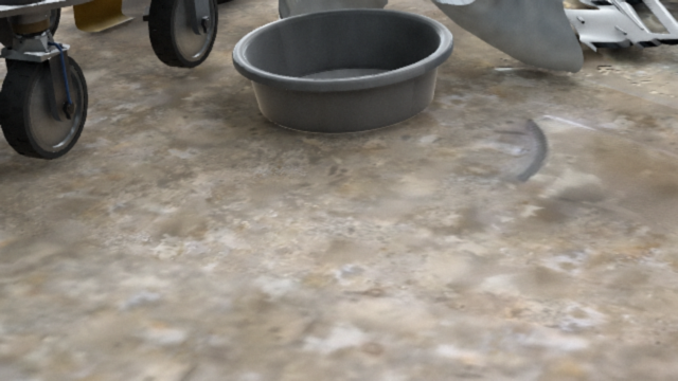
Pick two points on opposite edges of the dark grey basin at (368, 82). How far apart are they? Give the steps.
Actual size ≈ 31.4 cm
Edges: (236, 70), (437, 70)
Apparent size = 437 - 236 = 201 px
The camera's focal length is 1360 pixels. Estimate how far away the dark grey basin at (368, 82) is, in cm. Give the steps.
Depth = focal length * actual size / apparent size = 1360 * 31.4 / 201 = 212.5 cm
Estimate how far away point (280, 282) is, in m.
1.691
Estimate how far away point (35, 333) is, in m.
1.619
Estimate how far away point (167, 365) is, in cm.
153.4
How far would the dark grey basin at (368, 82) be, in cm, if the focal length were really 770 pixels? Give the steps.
Depth = focal length * actual size / apparent size = 770 * 31.4 / 201 = 120.3 cm
